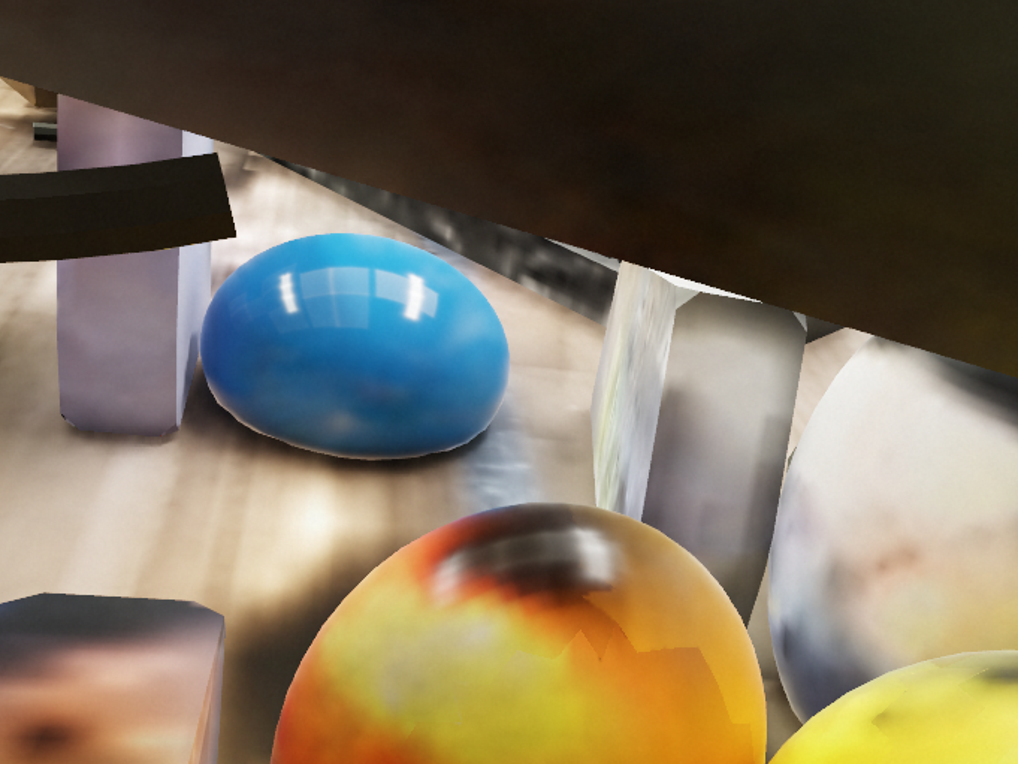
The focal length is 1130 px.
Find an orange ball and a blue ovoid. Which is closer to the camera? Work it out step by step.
Orange ball: pixel (553, 719), depth ≈ 11.6 cm
Blue ovoid: pixel (296, 308), depth ≈ 26.4 cm
Depths: 11.6 < 26.4
Answer: orange ball
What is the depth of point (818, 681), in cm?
19.7
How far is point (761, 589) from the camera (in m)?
0.26
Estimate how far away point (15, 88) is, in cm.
50.1
